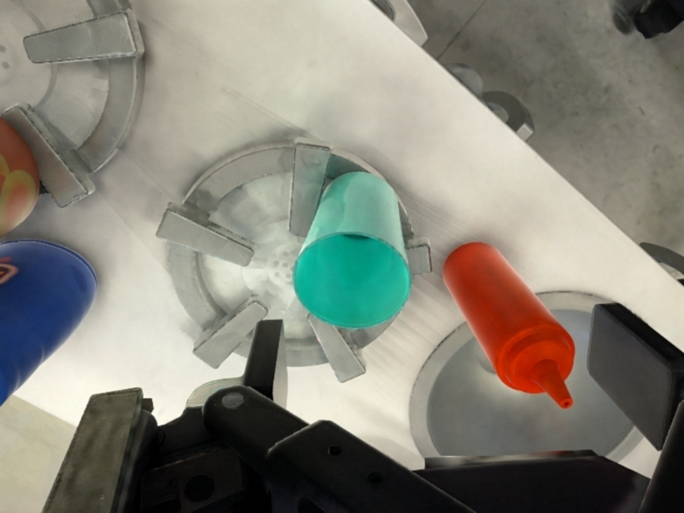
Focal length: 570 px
Tell me which of the teal cup at pixel x=339, y=269 and the point at x=100, y=342 is more distant from the lens.

the point at x=100, y=342

Find the distance between the point at x=530, y=279 and the camera. Roughly is fine.

33 centimetres

does the point at x=605, y=435 sit closer to the lens than the red ketchup bottle at pixel x=468, y=269 does
Yes or no?

no

